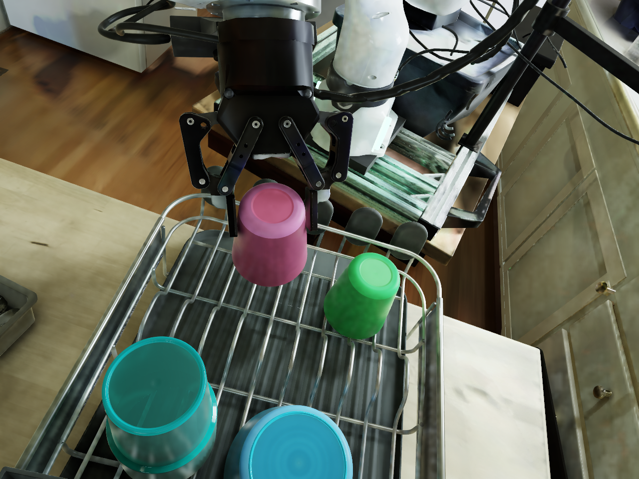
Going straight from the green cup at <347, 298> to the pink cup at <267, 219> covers 14.4 centimeters.
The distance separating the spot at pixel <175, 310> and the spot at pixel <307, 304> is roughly 15.9 centimeters.
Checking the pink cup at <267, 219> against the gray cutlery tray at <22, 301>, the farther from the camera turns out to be the gray cutlery tray.
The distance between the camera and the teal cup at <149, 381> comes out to 28.3 centimeters.
